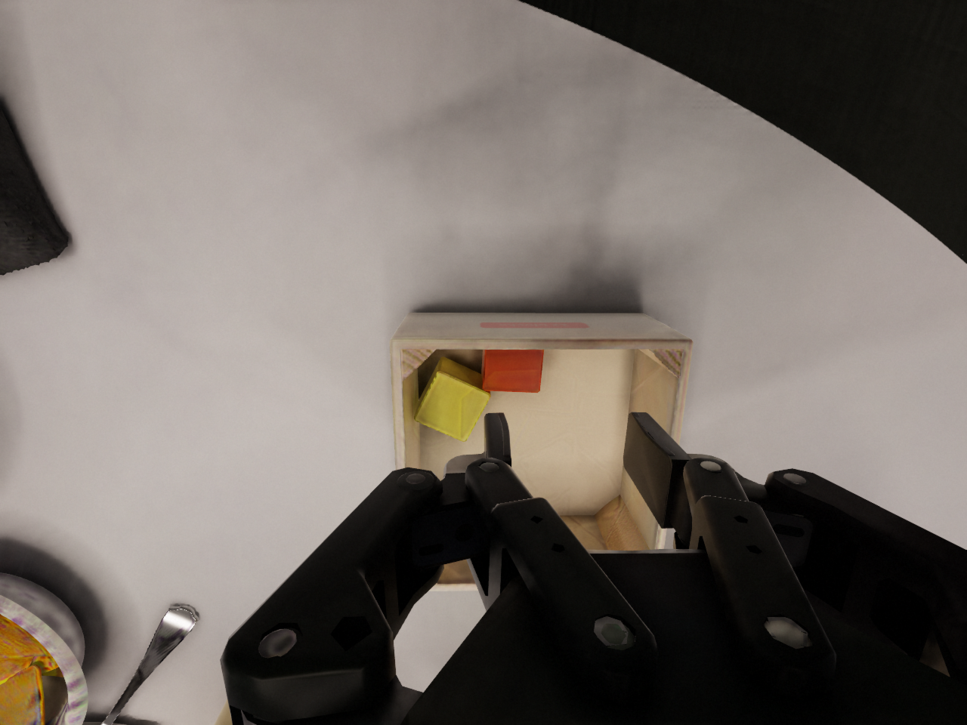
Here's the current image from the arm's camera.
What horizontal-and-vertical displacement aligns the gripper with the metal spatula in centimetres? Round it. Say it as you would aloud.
Left by twenty-two centimetres, down by eighteen centimetres.

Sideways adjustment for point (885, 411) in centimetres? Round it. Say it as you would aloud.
Right by twenty-one centimetres.

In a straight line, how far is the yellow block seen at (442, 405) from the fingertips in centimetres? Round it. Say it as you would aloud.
Nine centimetres.

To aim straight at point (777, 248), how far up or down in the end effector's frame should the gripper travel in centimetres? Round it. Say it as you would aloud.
Up by six centimetres.

